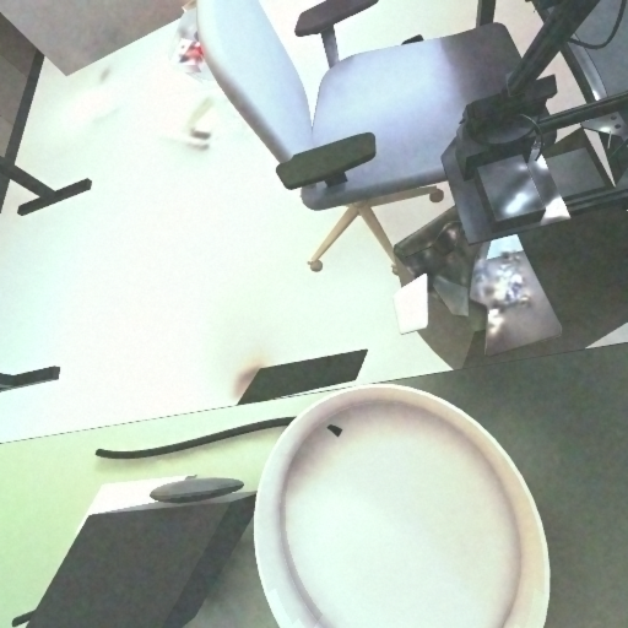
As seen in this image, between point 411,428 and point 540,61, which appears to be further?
point 540,61

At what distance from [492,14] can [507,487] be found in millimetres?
1723

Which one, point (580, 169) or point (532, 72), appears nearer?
point (532, 72)

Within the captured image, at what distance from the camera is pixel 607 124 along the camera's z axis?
0.590 metres

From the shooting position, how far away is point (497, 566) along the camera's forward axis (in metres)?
0.281

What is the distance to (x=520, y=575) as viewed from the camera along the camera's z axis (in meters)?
0.244

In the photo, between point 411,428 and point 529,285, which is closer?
point 411,428

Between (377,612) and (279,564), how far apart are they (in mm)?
96

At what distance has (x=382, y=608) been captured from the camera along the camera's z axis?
0.983ft

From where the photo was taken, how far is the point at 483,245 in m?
0.762

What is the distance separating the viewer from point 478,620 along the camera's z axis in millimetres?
272

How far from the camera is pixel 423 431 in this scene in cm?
33.2

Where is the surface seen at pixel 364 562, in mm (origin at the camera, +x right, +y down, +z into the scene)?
(46, 226, 315)

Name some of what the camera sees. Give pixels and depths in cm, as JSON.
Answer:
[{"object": "small white slab", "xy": [412, 294], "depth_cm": 36.8}]

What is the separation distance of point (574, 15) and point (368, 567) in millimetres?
542

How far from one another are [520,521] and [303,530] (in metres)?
0.191

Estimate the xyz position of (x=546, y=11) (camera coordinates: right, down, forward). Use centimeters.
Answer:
(47.7, -62.1, 71.2)

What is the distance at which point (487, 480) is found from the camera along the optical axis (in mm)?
301
